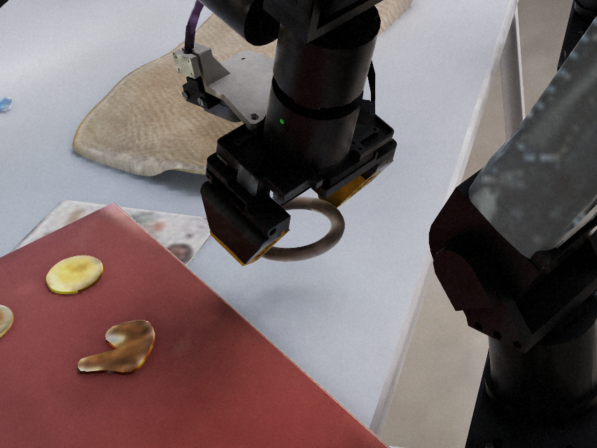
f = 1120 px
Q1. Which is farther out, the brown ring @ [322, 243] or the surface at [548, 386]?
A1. the brown ring @ [322, 243]

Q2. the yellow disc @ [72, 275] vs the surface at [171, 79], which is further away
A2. the surface at [171, 79]

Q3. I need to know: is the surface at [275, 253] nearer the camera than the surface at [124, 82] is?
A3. yes

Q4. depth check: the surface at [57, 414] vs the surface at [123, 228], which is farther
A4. the surface at [123, 228]

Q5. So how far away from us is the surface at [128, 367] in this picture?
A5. 754 mm

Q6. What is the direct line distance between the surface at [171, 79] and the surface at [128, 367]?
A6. 405 mm

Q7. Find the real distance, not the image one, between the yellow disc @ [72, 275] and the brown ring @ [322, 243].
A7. 208 mm

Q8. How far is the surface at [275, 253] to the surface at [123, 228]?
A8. 182 mm

